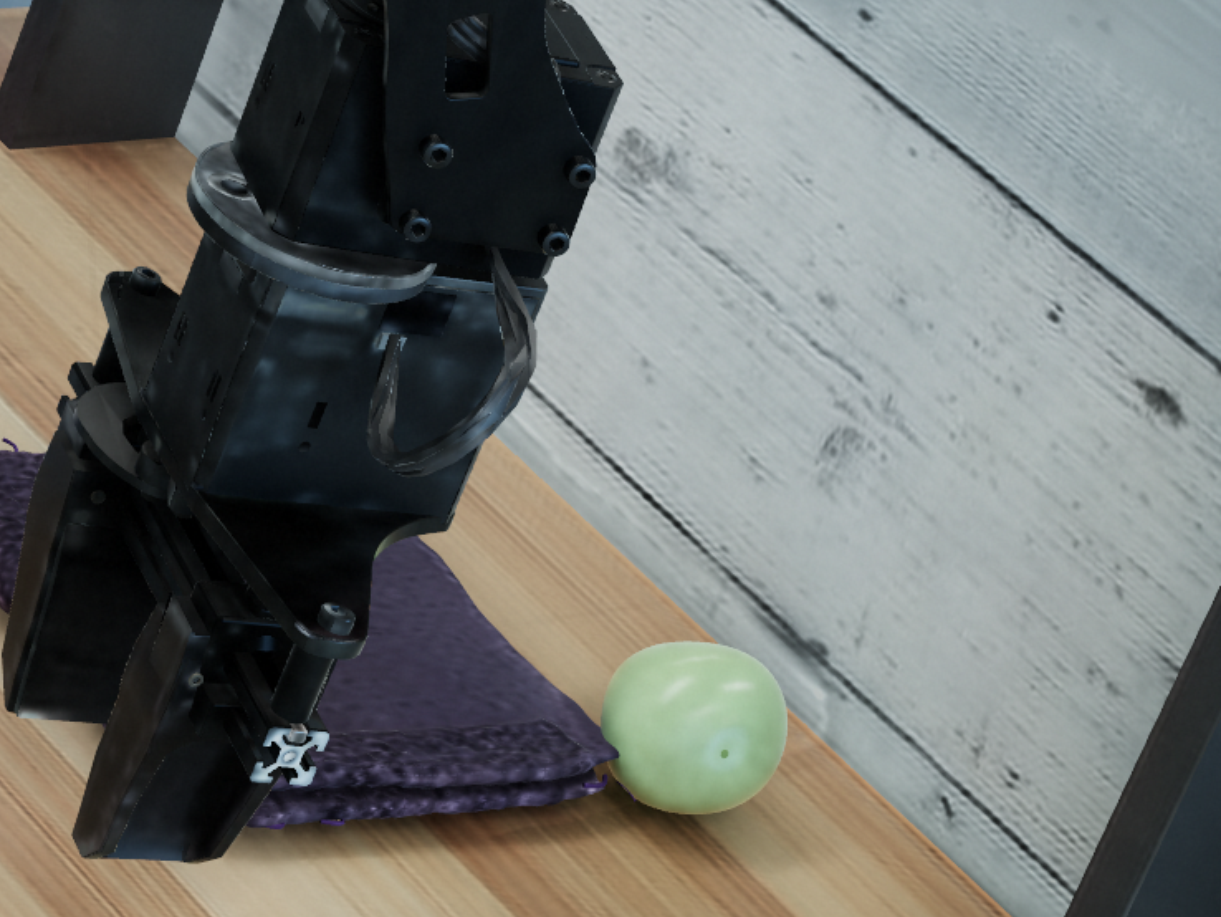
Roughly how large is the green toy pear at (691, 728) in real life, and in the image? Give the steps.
Real size ≈ 3.5 cm
Endpoints: (600, 728), (787, 728)
Size in pixels = 787 − 600 = 187 px
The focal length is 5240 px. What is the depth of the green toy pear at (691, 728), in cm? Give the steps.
Depth = focal length × real size ÷ size in pixels = 5240 × 3.5 ÷ 187 = 98.1 cm
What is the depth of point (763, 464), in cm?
102.6
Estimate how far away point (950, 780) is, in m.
1.00
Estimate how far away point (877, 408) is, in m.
1.00
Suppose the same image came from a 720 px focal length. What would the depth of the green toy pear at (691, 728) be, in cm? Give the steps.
Depth = focal length × real size ÷ size in pixels = 720 × 3.5 ÷ 187 = 13.5 cm
